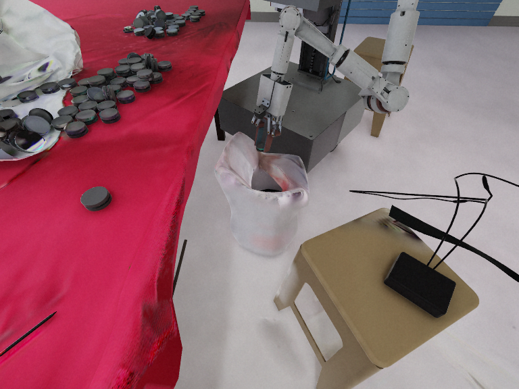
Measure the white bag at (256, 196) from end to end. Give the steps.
Real size: about 39.9 cm
Endpoints: (237, 240), (275, 153)
Size in the image = sqrt((275 - 237)^2 + (240 - 153)^2) = 95 px
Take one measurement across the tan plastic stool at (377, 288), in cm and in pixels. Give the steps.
Real size: about 40.9 cm
Endpoints: (302, 328), (439, 257)
Size in the image = sqrt((439 - 302)^2 + (328 - 257)^2) = 154 px
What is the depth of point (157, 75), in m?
0.554
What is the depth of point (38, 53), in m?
0.561
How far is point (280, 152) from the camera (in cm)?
113.6
